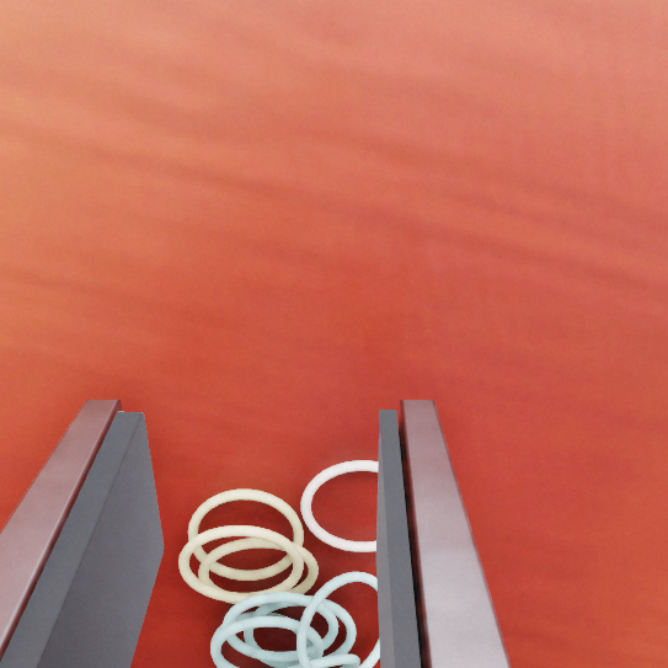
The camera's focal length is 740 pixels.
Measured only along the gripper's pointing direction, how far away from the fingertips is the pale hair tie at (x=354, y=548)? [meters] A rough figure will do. About 0.02 meters.
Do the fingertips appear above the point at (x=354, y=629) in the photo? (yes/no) Yes.
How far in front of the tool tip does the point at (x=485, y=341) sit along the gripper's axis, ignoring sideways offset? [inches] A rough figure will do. About 1 inch.
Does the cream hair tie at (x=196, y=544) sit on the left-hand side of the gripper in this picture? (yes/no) Yes.
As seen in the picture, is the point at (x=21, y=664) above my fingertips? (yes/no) No.
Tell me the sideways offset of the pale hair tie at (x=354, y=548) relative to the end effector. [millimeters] Right 12 millimeters.
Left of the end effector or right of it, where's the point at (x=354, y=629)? Right.
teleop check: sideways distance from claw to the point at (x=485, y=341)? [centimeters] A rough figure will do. Right 3 centimeters.
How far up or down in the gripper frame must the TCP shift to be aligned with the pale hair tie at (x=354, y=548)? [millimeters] It's 35 millimeters down in the gripper's frame.
